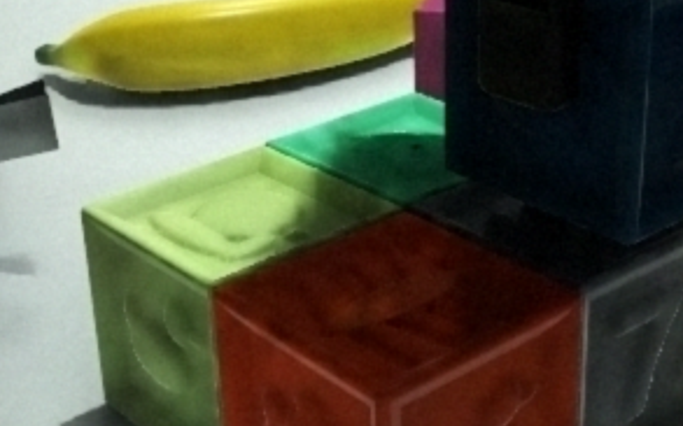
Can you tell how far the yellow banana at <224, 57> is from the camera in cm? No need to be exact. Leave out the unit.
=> 51
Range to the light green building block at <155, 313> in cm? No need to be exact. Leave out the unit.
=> 30
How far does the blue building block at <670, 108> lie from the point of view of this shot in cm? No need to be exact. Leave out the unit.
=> 26
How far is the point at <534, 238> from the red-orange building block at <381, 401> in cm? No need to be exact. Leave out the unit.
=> 7
